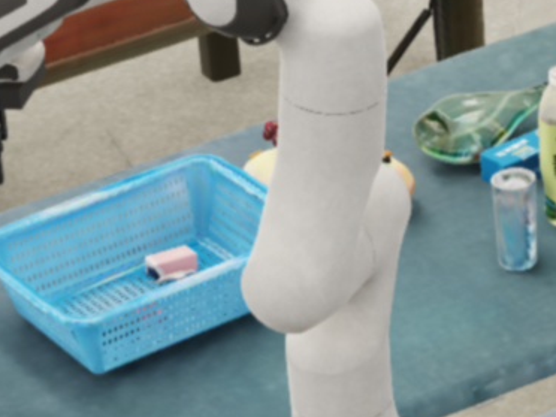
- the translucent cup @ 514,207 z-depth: 4.40 meters
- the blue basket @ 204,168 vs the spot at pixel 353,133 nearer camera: The spot at pixel 353,133
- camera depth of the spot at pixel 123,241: 4.51 meters
